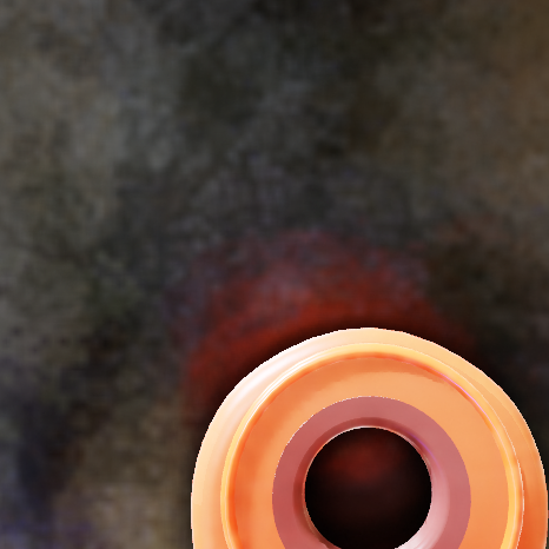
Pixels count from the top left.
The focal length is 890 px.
Input: Distance of pixel (330, 4) from the lens?
[A] 6.8 inches
[B] 3.2 inches
[C] 4.7 inches
Output: B
Input: Tell me if pixel (441, 323) is nearer to the camera than 2 inches.
[A] No
[B] Yes
Output: A
Input: What is the distance between pixel (441, 323) and pixel (330, 4), measured point to point?
Output: 1.3 inches
Input: Between pixel (237, 470) and pixel (345, 352), how far is it?
Output: 0.6 inches
Input: I want to know how far pixel (354, 481) is from pixel (57, 477).
[A] 0.7 inches
[B] 2.2 inches
[C] 1.2 inches
Output: C
